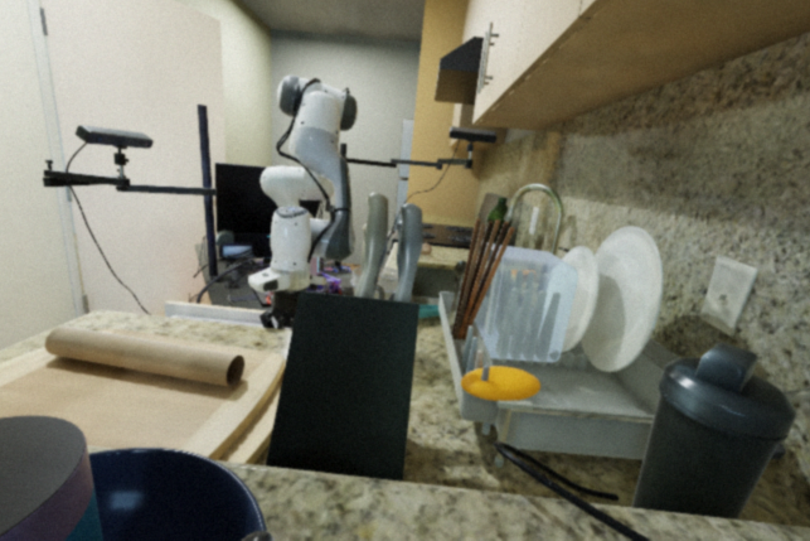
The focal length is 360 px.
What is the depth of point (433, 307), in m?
0.933
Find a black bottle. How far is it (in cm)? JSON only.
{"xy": [694, 436], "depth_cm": 30.7}
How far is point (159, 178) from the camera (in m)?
2.223
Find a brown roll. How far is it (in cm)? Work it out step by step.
Position in the image: (64, 347)
Endpoints: (46, 338), (243, 372)
Size in the image = √((243 - 46)² + (372 - 338)²) = 200 px
Actual size ≈ 28.5 cm
Distance = focal length × actual size / size in the image = 360 × 28.5 / 200 = 51.3 cm
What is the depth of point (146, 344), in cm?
51.3
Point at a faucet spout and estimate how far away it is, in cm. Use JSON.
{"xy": [548, 189], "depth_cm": 115.3}
